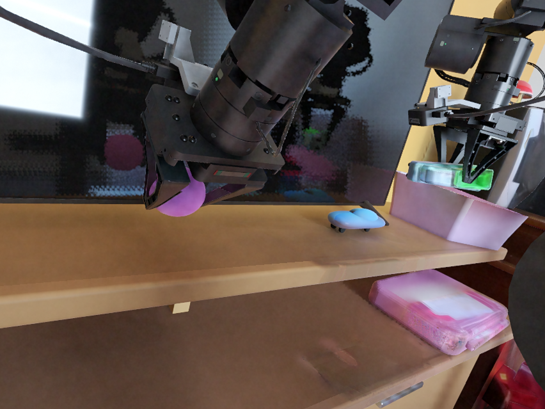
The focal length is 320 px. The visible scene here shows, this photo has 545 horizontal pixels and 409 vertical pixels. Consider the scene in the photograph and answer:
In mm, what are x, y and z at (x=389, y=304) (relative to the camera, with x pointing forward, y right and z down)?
(631, 217, 186)

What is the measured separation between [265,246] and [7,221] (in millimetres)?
271

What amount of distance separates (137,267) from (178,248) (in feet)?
0.199

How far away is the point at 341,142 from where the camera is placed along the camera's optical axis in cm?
55.9

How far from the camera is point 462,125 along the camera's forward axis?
492 millimetres

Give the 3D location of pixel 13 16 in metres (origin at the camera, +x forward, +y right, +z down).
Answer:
(0.158, -0.136, -0.098)

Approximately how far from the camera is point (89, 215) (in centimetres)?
35.5

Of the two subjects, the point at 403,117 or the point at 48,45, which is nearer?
the point at 48,45

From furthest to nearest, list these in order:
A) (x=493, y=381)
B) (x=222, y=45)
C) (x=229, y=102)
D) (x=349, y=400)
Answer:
(x=493, y=381) > (x=349, y=400) > (x=222, y=45) > (x=229, y=102)

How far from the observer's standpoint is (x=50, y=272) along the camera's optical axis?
242 millimetres

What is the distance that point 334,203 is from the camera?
0.605 m

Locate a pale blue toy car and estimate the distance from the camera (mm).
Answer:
(350, 221), 522 mm

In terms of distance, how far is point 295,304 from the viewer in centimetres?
58.5

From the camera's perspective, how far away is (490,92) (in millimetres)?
477

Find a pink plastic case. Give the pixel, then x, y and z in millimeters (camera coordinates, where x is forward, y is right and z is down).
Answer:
[454, 310], at (636, 337, 196)

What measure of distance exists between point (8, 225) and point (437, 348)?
633 millimetres

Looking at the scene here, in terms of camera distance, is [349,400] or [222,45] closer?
[222,45]

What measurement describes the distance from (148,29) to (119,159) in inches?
5.15

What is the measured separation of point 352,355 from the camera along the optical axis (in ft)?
1.625

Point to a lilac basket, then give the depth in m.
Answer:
[457, 219], 0.674 m
